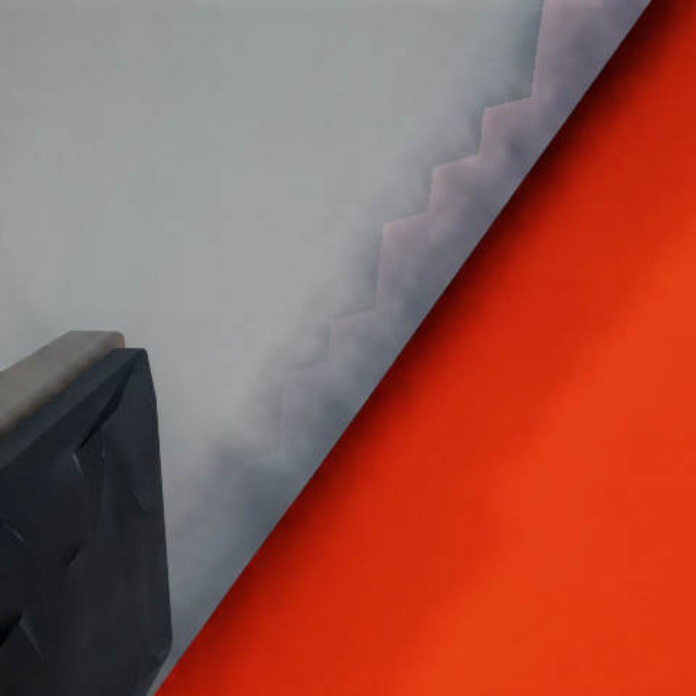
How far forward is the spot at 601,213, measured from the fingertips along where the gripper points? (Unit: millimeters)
66 mm.
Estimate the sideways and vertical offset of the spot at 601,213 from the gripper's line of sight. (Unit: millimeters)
Right by 11 mm; up by 10 mm.
